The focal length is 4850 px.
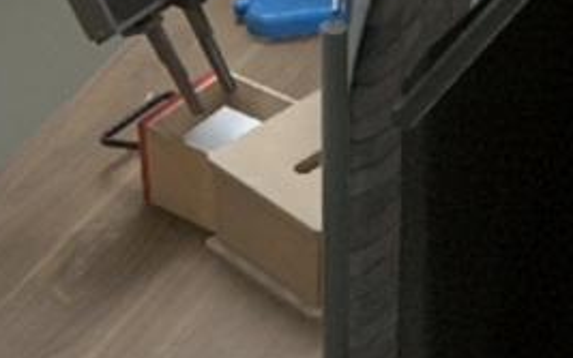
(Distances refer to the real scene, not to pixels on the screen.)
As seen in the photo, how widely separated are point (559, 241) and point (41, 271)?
33.67 inches

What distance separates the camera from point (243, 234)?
4.441 metres

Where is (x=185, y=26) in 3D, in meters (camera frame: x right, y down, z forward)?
(-0.099, -0.149, 4.749)

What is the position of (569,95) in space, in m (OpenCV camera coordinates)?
(0.213, -0.063, 3.644)

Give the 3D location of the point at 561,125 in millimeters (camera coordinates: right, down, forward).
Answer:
(207, -40, 3650)

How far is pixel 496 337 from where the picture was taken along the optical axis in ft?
12.076

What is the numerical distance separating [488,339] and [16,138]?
7.857ft

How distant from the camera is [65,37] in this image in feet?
20.204

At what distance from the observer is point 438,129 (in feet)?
11.269

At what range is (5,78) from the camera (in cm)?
609.2

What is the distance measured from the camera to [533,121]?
359.7 centimetres

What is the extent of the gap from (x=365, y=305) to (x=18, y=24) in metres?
2.639

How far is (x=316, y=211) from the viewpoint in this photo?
4356mm

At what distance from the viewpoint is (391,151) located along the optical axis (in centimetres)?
351.9

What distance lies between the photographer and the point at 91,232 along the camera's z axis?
14.779ft
